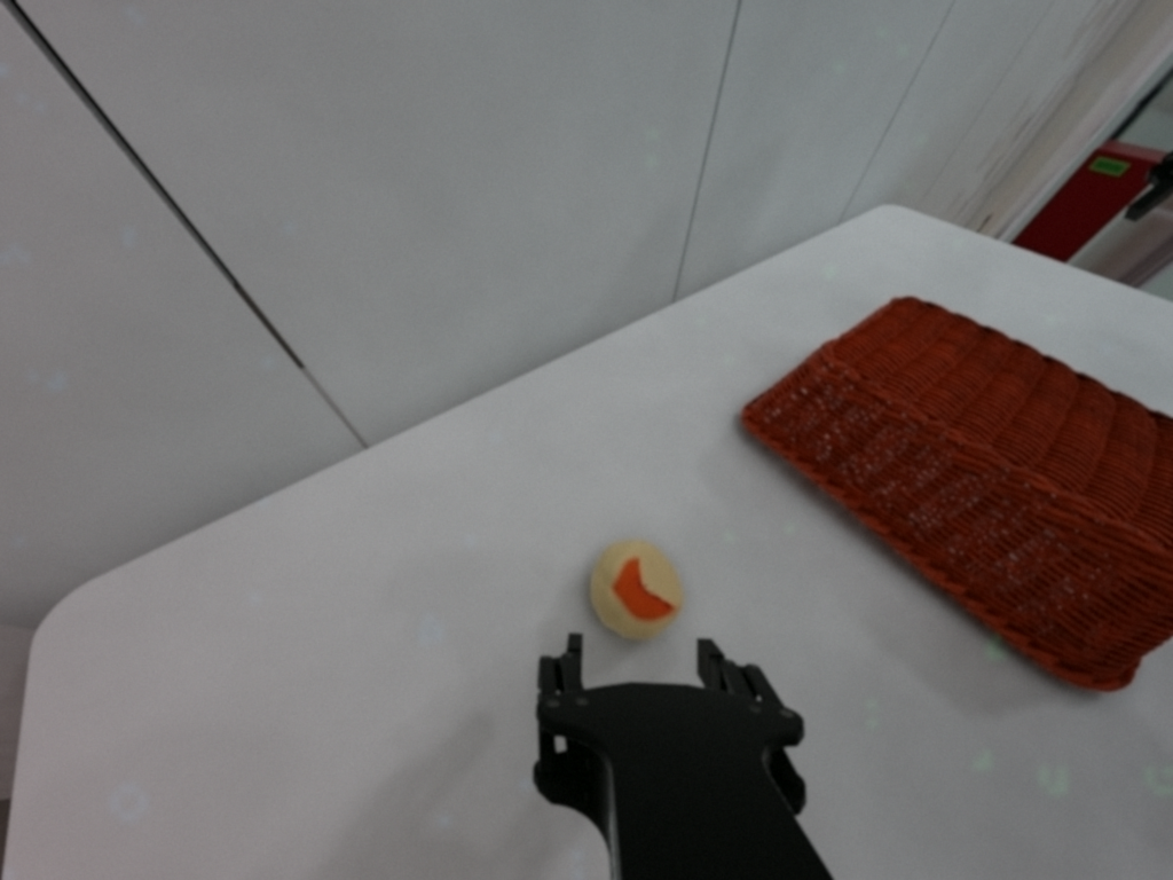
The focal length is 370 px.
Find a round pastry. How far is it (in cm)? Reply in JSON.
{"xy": [642, 574], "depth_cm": 22.1}
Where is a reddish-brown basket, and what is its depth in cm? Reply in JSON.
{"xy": [1022, 402], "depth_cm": 25.5}
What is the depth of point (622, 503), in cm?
30.8
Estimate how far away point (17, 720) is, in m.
0.28
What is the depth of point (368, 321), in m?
0.27
